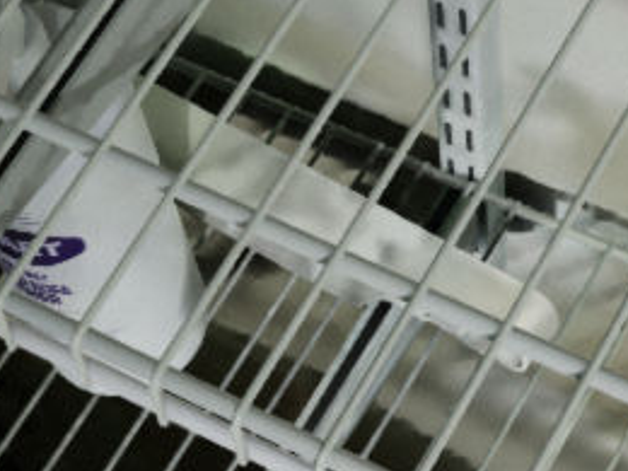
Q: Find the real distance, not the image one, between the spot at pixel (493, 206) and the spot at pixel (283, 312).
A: 313mm.
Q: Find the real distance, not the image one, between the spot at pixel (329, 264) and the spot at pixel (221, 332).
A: 877mm.
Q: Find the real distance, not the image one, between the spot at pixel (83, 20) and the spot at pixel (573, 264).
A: 517mm.
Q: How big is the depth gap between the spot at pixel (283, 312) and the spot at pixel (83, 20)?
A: 723mm.
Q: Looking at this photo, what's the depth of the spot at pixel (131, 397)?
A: 583mm.
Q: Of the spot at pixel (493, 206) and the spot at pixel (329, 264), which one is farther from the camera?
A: The spot at pixel (493, 206).
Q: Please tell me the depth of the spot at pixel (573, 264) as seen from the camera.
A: 1104mm.
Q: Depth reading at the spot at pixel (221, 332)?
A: 1443mm.
